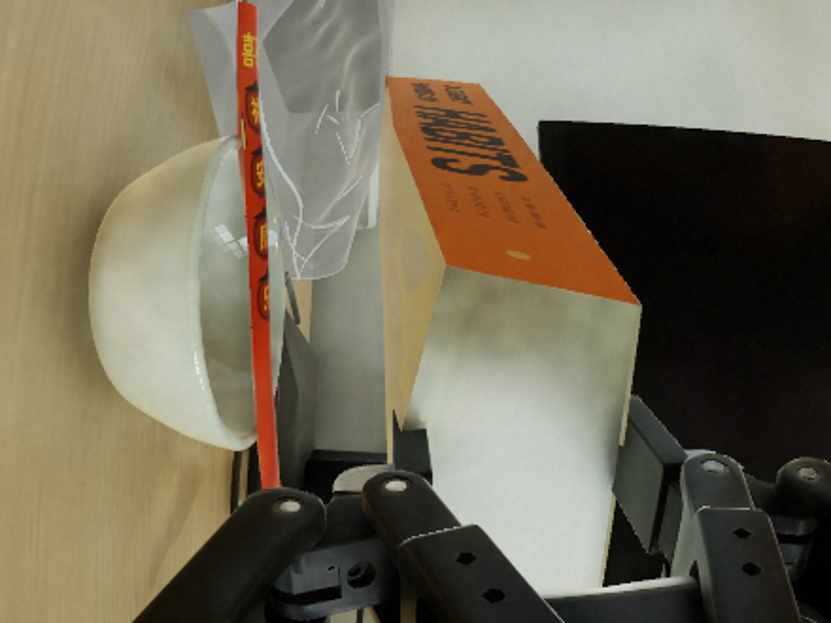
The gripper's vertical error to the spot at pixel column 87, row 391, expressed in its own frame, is 31 mm down.
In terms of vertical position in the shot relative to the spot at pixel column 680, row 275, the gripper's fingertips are further down.
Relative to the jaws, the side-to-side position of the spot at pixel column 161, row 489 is 144 mm to the left.
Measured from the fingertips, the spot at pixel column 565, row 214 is 56 mm away.
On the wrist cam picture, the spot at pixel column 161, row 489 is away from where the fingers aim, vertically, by 107 mm down.
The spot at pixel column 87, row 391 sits 184 mm from the gripper's fingertips.
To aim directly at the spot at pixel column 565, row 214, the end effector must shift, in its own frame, up.
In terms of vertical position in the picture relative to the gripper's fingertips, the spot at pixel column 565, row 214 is further up.
